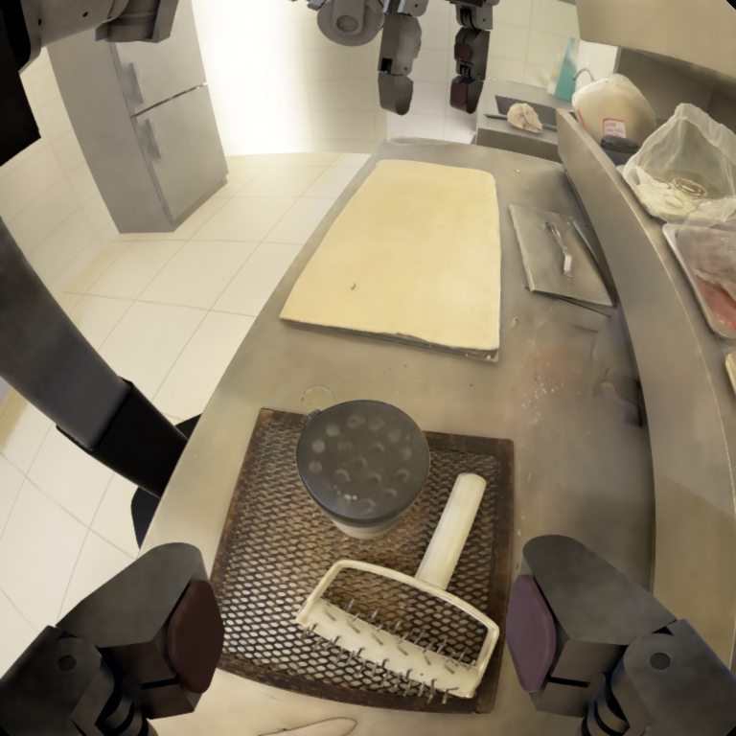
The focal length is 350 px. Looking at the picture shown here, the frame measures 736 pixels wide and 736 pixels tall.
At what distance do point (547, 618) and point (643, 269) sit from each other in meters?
0.370

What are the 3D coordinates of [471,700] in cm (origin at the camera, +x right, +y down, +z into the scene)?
(7.8, 25.0, 17.5)

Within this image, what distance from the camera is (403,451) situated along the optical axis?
197 mm

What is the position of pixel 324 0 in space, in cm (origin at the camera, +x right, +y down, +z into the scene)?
(-5.7, -48.1, 28.1)

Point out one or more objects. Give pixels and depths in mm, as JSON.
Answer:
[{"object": "crumpled rag", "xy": [517, 115], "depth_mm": 879}, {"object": "dark baking tray", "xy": [486, 356], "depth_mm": 360}, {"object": "cream dough sheet", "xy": [397, 231], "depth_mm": 493}, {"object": "dark mesh screen", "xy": [502, 577], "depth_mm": 233}, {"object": "white spiked dough roller", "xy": [350, 633], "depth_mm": 188}, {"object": "flat metal lid", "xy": [541, 243], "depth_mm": 482}]

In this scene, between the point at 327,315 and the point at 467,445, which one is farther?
the point at 327,315

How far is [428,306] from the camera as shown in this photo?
15.74 inches

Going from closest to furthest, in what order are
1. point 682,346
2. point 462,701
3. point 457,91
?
point 462,701 → point 682,346 → point 457,91

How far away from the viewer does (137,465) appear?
1.693ft

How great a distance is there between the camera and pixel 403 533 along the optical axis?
263 mm

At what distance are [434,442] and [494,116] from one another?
3.969ft

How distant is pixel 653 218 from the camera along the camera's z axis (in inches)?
10.79

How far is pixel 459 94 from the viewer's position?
14.33 inches

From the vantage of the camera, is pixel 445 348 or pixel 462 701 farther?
pixel 445 348

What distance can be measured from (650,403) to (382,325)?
0.297m

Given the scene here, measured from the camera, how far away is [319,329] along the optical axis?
1.292 ft

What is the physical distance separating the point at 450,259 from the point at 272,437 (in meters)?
0.320

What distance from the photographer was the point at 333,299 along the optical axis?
41.1 centimetres
